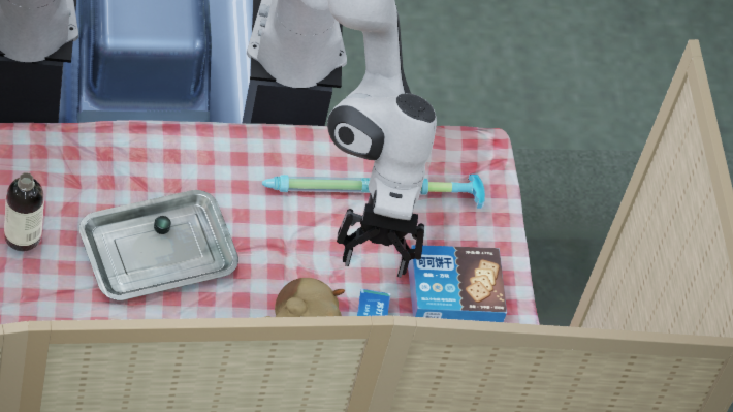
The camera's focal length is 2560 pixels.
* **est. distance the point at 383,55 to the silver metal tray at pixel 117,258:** 2 feet.
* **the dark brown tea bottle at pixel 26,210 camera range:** 14 feet.
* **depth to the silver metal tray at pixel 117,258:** 15 feet.
